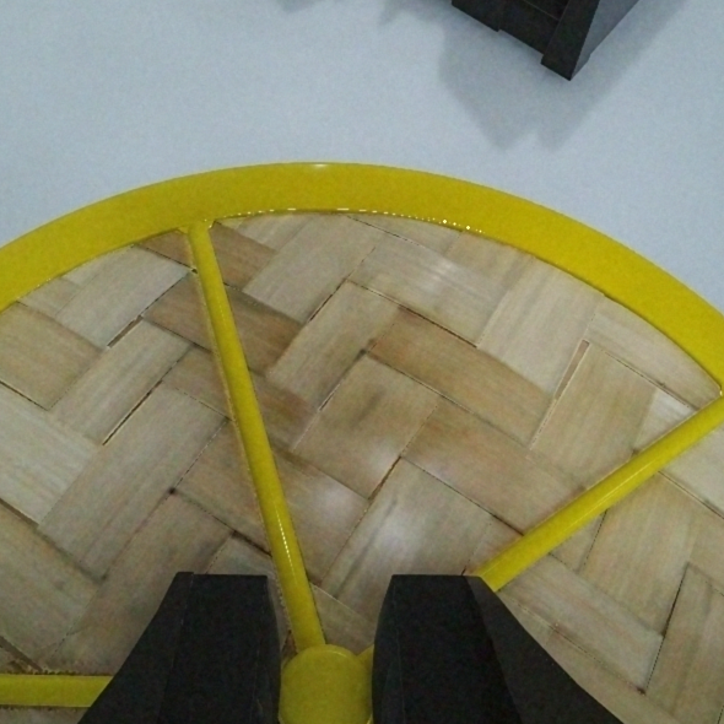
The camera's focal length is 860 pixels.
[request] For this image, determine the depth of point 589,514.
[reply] 13.8 centimeters
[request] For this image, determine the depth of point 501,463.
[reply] 14.1 centimeters
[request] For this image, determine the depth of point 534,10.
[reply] 36.3 centimeters
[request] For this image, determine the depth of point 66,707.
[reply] 12.2 centimeters
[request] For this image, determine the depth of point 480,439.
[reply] 14.3 centimeters
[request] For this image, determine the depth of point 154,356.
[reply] 15.1 centimeters
